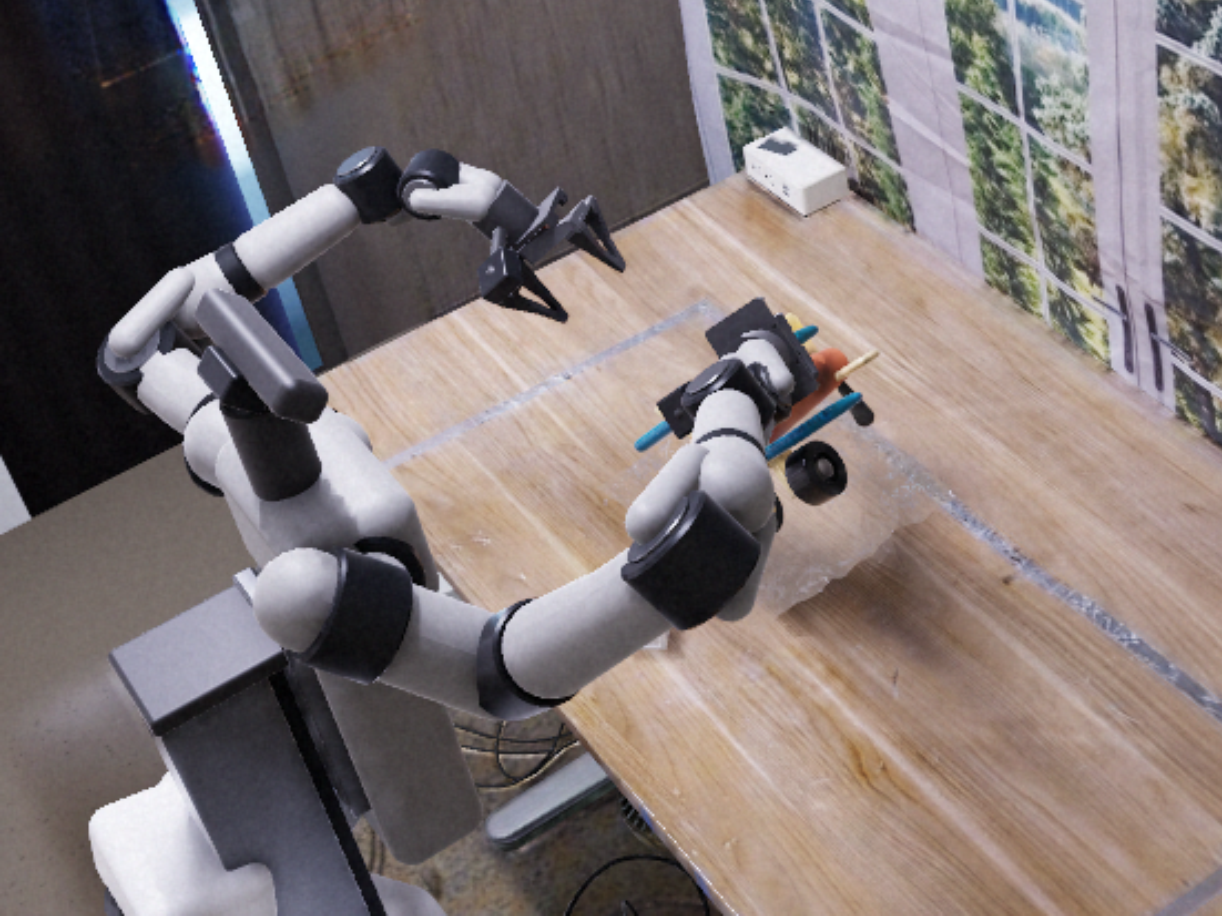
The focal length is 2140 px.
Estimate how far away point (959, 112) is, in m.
2.43
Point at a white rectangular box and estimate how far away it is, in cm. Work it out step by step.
Position in the image: (766, 163)
Edge pixels: (777, 196), (813, 145)
Size in the image = √((813 − 777)² + (196 − 145)²) = 62 px
Physical size ≈ 8.2 cm
Distance = focal length × physical size ÷ size in the image = 2140 × 8.2 ÷ 62 = 283.0 cm
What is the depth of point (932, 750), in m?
2.04
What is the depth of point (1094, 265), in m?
2.33
